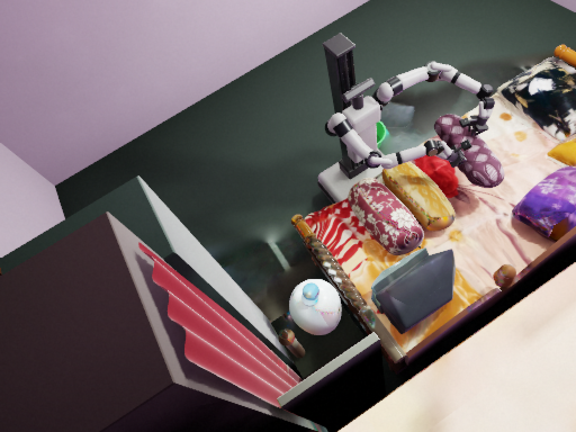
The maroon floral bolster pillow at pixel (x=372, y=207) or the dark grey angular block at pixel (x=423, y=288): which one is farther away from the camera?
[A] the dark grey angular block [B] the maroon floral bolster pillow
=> [B] the maroon floral bolster pillow
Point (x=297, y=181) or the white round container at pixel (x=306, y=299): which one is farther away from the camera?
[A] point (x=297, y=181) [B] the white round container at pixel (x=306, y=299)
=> [A] point (x=297, y=181)
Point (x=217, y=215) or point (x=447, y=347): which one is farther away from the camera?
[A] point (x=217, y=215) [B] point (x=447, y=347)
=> [A] point (x=217, y=215)
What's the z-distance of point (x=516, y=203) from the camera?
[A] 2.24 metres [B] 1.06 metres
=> [A] 2.24 metres
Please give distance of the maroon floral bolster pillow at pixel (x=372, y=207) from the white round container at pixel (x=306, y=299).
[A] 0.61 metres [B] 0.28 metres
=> [A] 0.61 metres
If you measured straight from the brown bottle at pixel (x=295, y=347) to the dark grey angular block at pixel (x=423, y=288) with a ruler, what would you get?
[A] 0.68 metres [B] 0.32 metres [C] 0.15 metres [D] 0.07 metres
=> [A] 0.68 metres
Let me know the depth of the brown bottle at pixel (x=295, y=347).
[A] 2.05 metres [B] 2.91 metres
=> [A] 2.05 metres
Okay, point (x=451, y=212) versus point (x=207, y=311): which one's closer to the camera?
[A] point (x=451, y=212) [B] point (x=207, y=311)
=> [B] point (x=207, y=311)
